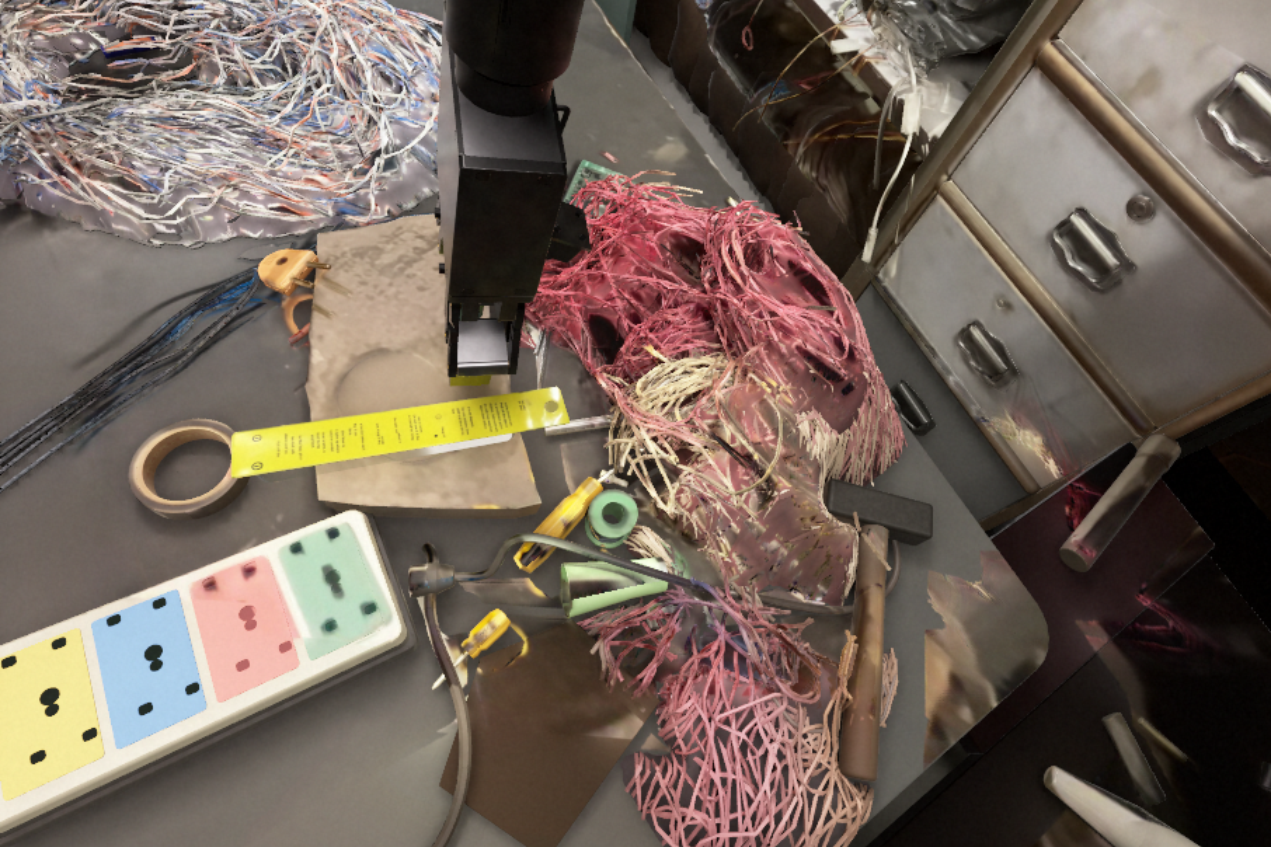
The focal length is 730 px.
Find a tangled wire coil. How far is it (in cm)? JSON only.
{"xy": [199, 159], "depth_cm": 53.7}
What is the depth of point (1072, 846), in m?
0.539
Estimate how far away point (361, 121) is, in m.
0.604
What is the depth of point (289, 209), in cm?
56.4
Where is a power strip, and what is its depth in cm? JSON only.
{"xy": [223, 655], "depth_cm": 39.6}
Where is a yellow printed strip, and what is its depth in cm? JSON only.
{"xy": [488, 425], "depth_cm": 47.4}
